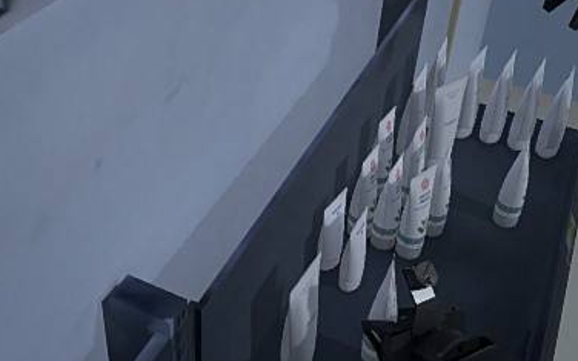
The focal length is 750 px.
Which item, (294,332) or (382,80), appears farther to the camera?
(382,80)

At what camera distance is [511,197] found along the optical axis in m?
1.155

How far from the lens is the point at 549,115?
1.300 meters

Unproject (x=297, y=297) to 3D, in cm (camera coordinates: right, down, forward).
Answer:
(0.9, 13.1, 85.9)

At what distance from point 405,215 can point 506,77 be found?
0.368 metres

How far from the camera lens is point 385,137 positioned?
3.795ft

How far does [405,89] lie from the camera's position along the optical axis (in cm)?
143.0

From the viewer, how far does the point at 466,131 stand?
136.9 cm

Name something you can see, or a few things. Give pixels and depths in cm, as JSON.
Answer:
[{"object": "large white tube", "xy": [523, 114], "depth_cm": 130.7}]

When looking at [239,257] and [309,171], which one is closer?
[239,257]

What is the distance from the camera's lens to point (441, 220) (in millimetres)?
1149

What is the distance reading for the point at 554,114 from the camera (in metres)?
1.286

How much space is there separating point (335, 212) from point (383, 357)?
24.5 cm

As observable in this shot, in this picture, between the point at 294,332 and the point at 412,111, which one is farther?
the point at 412,111

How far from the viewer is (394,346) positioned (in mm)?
819

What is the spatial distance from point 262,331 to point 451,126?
50.6 centimetres

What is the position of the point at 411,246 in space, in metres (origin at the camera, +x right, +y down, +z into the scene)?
(0.176, 0.095, 1.109)

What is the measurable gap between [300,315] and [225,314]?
0.387 ft
